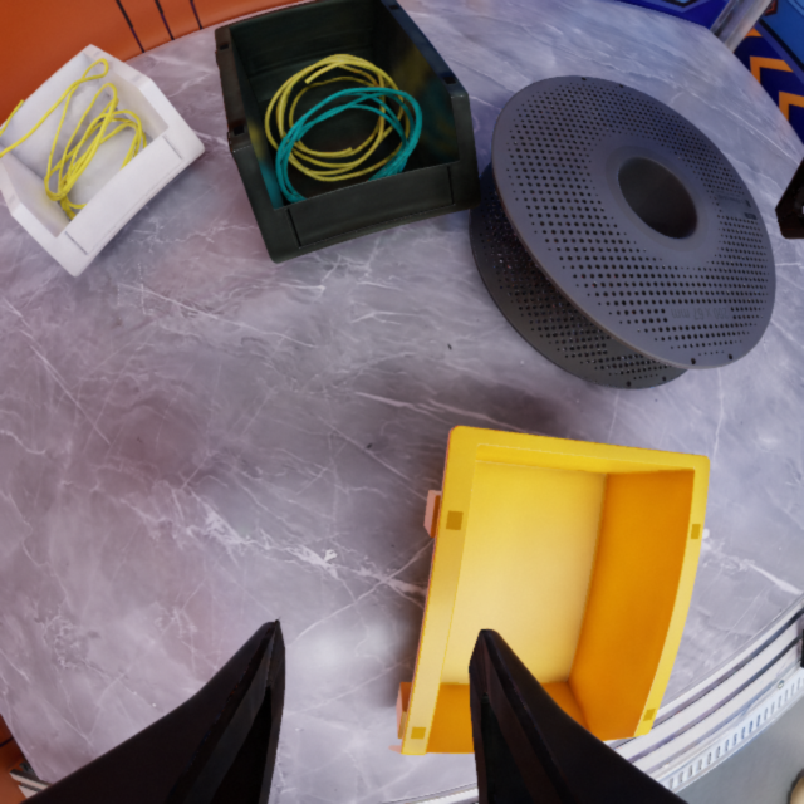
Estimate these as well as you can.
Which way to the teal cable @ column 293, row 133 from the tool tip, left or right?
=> Left
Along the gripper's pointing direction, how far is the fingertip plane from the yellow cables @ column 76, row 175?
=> 17.7 cm
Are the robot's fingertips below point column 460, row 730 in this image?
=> No
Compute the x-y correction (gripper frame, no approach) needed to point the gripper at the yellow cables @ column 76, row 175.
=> Left by 22.5 cm, then up by 17.3 cm
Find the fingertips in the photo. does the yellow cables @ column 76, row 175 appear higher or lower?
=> Higher
